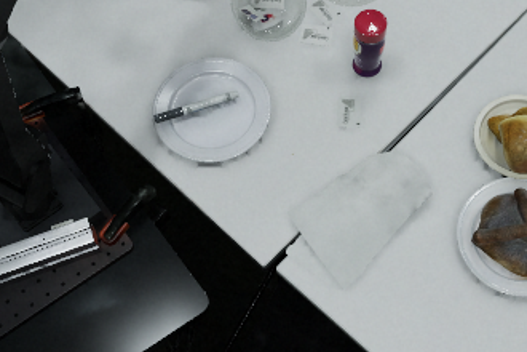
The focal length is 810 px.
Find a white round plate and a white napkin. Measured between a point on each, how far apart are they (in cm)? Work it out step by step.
White round plate: at (221, 122), depth ≈ 128.1 cm
White napkin: at (339, 234), depth ≈ 120.2 cm
Difference in the image plane ≈ 25.5 cm
Depth difference = 128.1 - 120.2 = 7.9 cm
Straight-line distance = √(difference in the image plane² + depth difference²) = √(25.5² + 7.9²) = 26.7 cm
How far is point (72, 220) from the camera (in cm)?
115.7
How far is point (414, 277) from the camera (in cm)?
118.3
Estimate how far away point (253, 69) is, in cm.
131.9
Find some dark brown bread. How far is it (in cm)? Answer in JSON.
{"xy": [503, 231], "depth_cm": 116.6}
